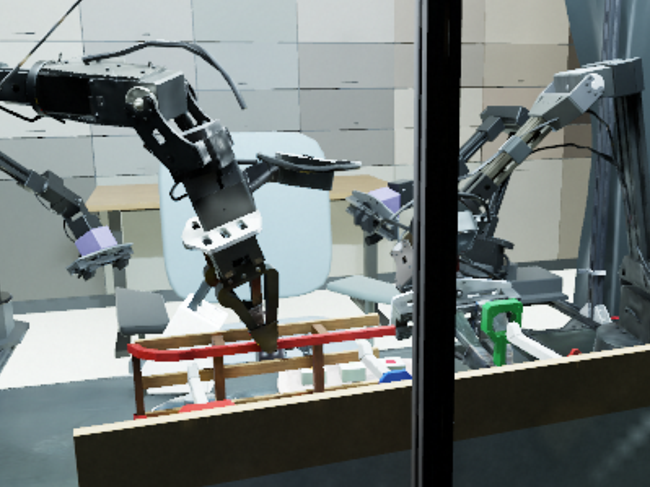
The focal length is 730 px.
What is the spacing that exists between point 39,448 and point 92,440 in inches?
21.05

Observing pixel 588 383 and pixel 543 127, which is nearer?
pixel 588 383

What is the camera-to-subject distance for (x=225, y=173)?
1.954 feet

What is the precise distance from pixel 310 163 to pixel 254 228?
0.277 ft

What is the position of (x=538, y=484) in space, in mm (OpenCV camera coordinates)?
(163, 184, 544)

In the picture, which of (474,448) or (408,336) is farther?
(408,336)

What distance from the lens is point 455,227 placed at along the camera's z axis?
0.400m

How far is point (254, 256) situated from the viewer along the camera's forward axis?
555 millimetres

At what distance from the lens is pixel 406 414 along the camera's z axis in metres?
0.500

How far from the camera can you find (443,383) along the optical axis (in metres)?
0.417

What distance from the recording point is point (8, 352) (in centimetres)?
125.2

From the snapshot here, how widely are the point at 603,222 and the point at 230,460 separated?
99.4 centimetres

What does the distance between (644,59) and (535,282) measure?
1.585ft

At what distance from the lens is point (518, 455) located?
534 millimetres

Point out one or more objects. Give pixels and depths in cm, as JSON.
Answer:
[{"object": "spade", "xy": [515, 308], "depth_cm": 71.1}]

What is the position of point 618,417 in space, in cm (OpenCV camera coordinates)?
(22.9, 13.6, 55.5)

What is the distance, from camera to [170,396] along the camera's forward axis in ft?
3.473

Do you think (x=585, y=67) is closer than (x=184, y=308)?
Yes
